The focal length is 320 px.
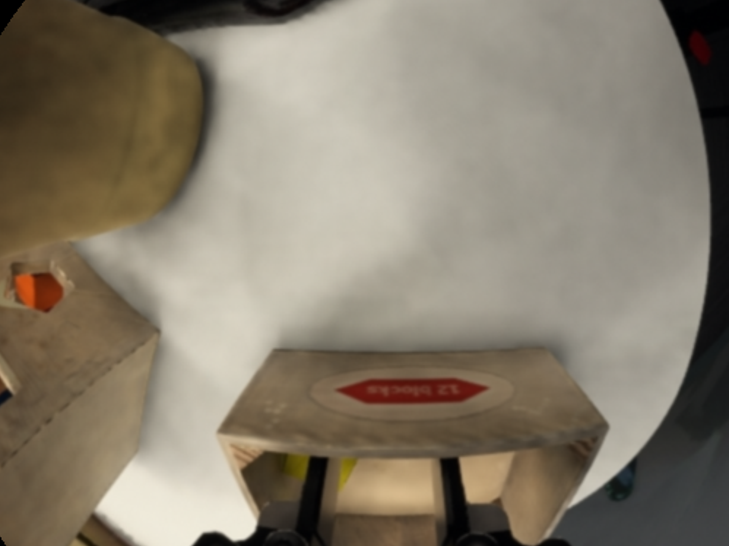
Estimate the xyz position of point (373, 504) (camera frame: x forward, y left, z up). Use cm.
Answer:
(16.7, -0.2, -14.5)

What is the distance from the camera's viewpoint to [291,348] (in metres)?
0.145

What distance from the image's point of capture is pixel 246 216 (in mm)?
131

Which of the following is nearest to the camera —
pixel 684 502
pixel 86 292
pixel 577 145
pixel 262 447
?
pixel 262 447

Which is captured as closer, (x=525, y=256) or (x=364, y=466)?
(x=525, y=256)

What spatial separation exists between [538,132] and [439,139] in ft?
0.139

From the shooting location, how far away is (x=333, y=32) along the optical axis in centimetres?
10.8

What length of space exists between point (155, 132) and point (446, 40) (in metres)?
0.115

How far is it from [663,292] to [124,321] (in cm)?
28.7

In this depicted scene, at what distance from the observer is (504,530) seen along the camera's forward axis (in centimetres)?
6.2

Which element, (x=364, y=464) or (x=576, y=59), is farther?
(x=364, y=464)

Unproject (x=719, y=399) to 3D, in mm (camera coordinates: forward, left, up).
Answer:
(638, -1405, -496)

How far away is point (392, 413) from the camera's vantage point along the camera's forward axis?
9.8 centimetres

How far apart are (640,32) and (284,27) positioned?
0.172 meters

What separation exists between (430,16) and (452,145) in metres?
0.058

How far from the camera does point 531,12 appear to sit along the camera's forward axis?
95 mm

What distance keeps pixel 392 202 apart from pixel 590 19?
134 millimetres

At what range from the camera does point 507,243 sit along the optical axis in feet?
0.405

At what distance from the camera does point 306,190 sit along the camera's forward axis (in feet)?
0.413

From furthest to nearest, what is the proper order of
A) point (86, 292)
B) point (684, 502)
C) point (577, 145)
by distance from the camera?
point (684, 502) → point (86, 292) → point (577, 145)

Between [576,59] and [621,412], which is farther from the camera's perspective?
[621,412]

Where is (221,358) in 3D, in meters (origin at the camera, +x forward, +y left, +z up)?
(0.151, 0.074, -0.043)

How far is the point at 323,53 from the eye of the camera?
0.362ft
